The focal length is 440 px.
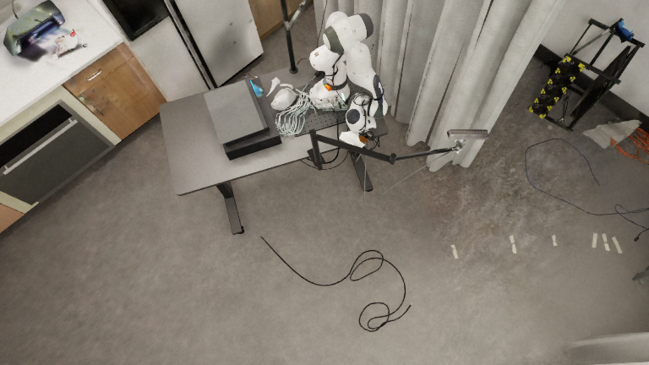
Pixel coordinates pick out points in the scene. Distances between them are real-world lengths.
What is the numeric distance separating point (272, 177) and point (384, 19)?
1383 millimetres

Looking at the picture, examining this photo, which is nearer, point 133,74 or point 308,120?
point 308,120

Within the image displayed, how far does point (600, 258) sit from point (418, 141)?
1.424m

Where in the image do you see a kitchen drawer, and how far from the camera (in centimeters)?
(100, 72), 278.7 centimeters

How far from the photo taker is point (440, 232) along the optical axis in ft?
9.936

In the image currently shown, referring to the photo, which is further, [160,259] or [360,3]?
[160,259]

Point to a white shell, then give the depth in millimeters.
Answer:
(281, 95), 2410 millimeters

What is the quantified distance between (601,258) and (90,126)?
3553 mm

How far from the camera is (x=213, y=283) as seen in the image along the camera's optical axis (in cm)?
302.2

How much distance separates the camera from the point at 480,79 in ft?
7.510

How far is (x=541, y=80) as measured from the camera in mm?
3406

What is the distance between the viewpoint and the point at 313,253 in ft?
9.984

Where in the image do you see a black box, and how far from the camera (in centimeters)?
(268, 142), 235.3 centimeters

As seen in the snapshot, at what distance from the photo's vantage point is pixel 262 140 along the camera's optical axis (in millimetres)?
2320

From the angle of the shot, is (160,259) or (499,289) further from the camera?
(160,259)

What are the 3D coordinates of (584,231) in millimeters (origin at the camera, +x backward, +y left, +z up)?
(-2955, -1747, -332)

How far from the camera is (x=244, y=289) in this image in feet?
9.810

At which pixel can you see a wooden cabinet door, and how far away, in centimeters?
(133,93), 313.6 centimeters

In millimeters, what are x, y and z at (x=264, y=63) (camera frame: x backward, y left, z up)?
(-3670, 505, 992)

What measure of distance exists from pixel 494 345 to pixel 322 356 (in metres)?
1.080

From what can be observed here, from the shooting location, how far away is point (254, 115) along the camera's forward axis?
91.78 inches
